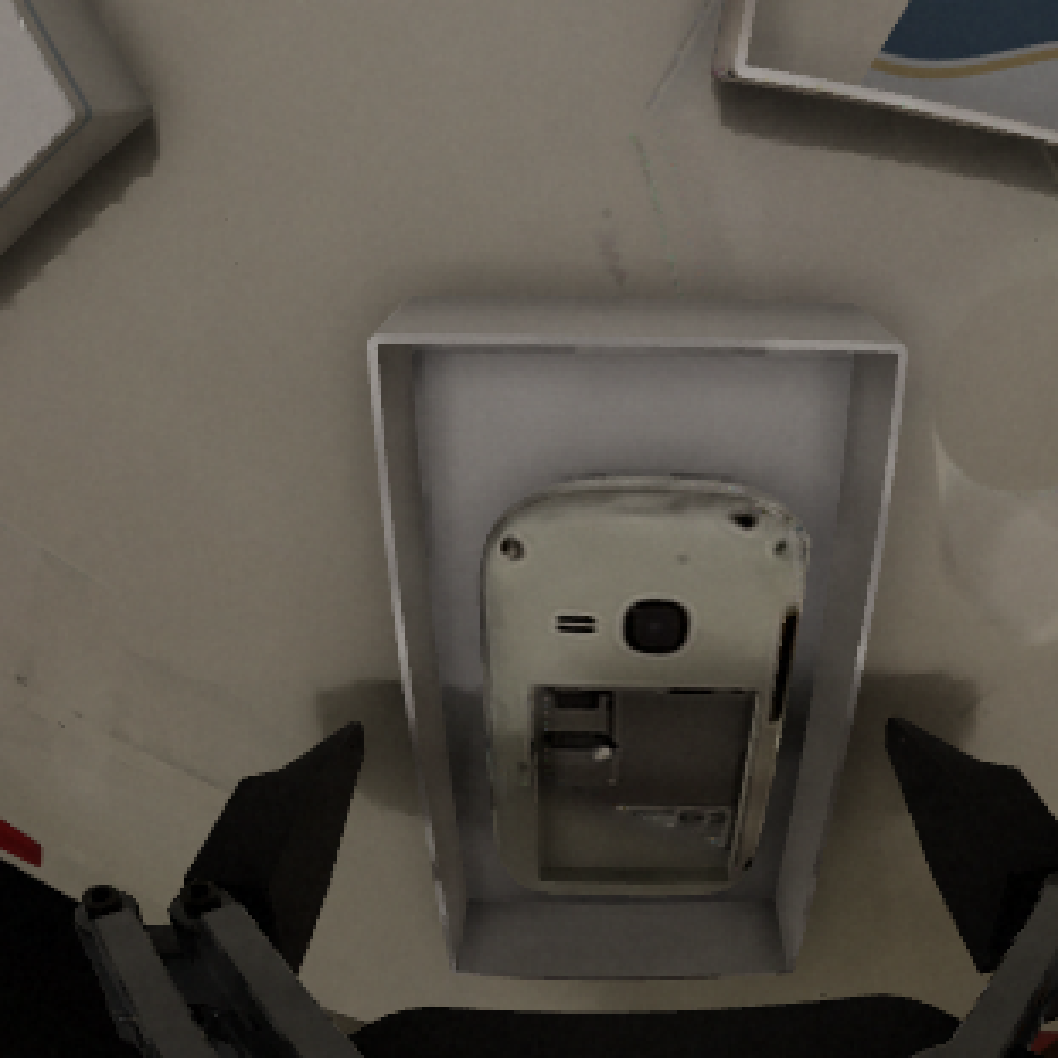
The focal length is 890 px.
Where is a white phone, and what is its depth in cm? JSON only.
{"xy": [617, 787], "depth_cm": 17.4}
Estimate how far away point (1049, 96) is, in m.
0.143
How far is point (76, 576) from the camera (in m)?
0.180
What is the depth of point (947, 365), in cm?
16.2
